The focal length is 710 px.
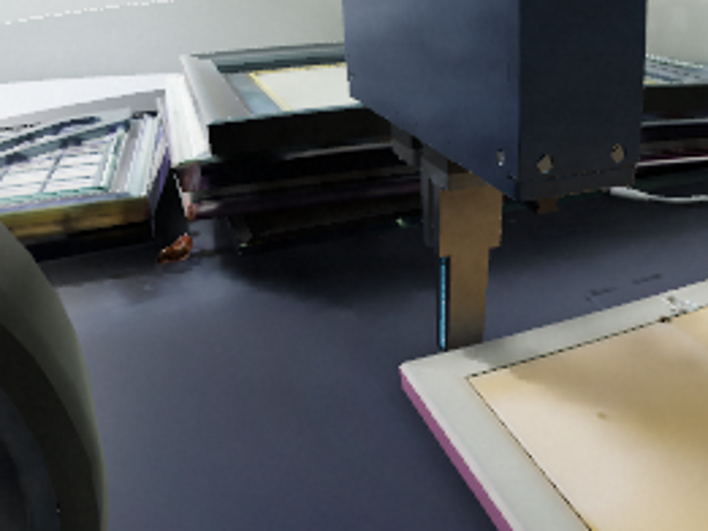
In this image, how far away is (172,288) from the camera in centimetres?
39.1

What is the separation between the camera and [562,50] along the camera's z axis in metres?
0.17

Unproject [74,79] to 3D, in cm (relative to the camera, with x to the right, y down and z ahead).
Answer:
(-48.9, -32.6, 114.0)

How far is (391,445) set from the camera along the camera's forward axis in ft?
0.86

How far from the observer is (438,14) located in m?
0.21

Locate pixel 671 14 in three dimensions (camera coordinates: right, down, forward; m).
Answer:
(0.398, -0.313, 0.783)

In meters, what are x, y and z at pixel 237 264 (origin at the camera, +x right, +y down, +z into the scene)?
(-0.069, -0.001, 0.415)

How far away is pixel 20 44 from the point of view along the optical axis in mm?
1162

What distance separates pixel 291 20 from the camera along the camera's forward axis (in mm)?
968

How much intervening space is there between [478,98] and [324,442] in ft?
0.47

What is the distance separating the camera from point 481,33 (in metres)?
0.19

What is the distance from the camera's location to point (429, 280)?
38.2 centimetres

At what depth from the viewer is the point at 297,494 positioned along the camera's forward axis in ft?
0.79

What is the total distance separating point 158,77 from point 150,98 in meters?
0.18
